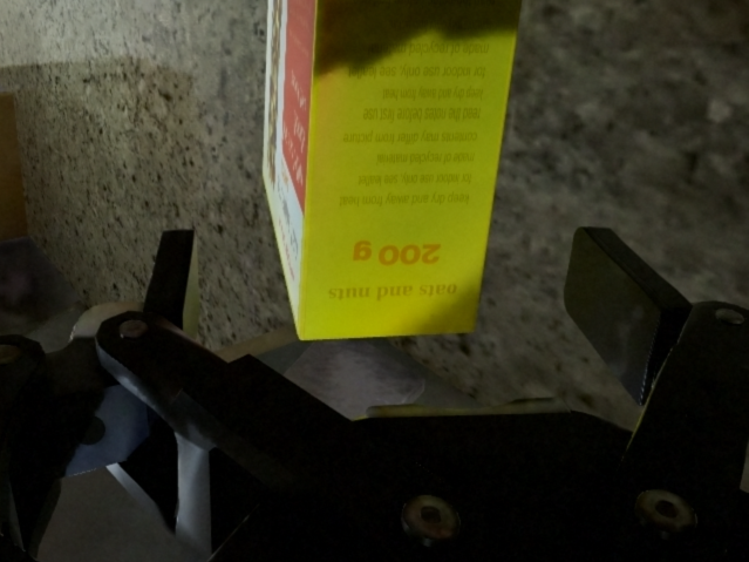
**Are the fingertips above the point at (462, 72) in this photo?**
no

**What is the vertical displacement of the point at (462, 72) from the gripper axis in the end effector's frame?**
up by 4.0 cm

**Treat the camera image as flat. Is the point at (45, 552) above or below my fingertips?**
below

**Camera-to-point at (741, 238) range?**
26.0 cm

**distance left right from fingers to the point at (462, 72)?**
right by 2.1 cm

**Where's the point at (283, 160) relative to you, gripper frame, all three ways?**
left by 1.9 cm, up by 0.1 cm, forward by 5.6 cm

